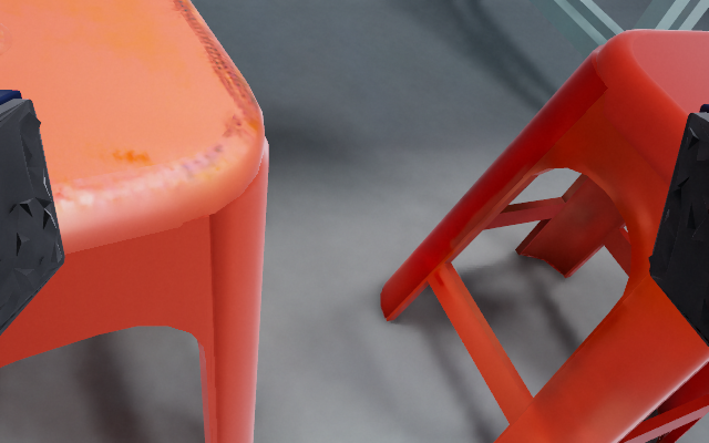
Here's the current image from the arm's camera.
From the camera, how far is the spot at (422, 259)?
A. 82.0 centimetres
B. 26.7 centimetres
C. 46.8 centimetres
A
Depth estimate for the spot at (229, 120), please.
A. 17.4 centimetres
B. 8.5 centimetres
C. 35.5 centimetres
C
What is the distance between the spot at (219, 194) and the spot at (213, 237), measured point to point?
A. 3.0 centimetres
B. 1.6 centimetres
A
Compared with the spot at (396, 189), is the spot at (219, 194) closer to the camera?
A. Yes
B. No
A
Depth reading at the spot at (45, 84)?
A. 71.3 centimetres
B. 33.0 centimetres
B
How far from the camera would you say the spot at (583, 256) is?
A. 441.2 centimetres
B. 101.7 centimetres
C. 48.8 centimetres
D. 211.8 centimetres
B
Taking 50 centimetres as the threshold, is the spot at (213, 237) beyond it from the camera?
A. Yes
B. No
B
Find the distance between the spot at (396, 189) and the spot at (45, 84).
A. 46.6 centimetres
B. 228.9 centimetres
C. 134.6 centimetres
D. 79.2 centimetres
D
